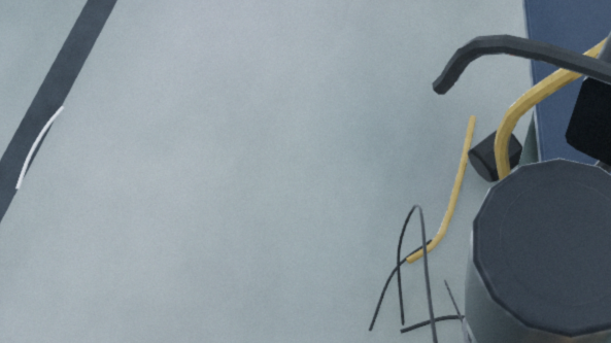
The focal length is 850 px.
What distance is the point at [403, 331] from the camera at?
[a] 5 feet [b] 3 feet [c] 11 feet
[a]
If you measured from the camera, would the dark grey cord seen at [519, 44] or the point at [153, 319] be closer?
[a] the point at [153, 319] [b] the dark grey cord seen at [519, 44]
[b]
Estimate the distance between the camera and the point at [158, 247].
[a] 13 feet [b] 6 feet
[b]
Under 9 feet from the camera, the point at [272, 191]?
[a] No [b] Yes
[b]
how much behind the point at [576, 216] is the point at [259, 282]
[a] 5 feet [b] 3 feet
[a]
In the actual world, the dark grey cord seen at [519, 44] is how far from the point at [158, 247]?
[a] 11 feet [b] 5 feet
[b]
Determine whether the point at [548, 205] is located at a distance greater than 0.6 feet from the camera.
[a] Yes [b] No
[a]
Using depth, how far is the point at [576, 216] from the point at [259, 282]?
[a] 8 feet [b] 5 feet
[b]
